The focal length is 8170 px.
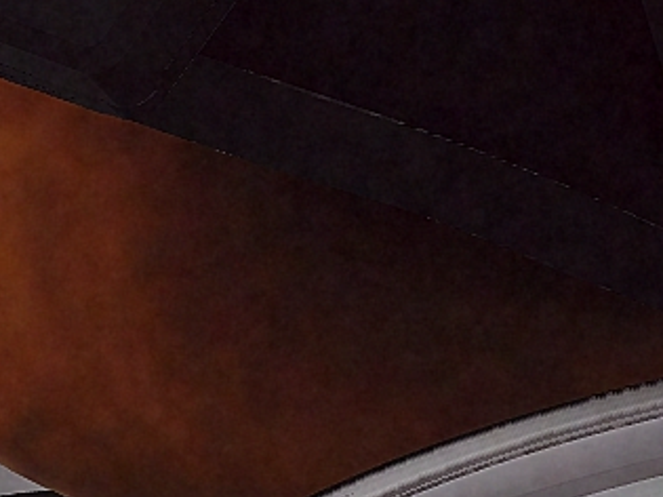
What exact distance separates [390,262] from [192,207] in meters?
0.015

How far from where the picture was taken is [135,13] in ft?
1.496

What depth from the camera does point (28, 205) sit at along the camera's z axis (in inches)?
20.10

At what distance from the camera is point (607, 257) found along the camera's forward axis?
0.522m

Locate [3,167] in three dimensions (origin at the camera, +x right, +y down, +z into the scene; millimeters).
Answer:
(-21, -5, 511)

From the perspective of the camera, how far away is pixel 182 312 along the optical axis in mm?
513

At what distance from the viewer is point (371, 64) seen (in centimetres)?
50.2

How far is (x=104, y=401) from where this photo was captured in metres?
0.515

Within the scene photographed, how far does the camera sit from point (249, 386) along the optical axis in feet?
1.694

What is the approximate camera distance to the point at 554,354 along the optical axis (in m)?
0.528

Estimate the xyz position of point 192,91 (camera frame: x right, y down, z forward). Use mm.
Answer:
(-8, -9, 469)

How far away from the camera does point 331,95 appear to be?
50.1cm

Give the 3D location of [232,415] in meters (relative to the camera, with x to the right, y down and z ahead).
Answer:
(-0.006, 0.011, 0.517)
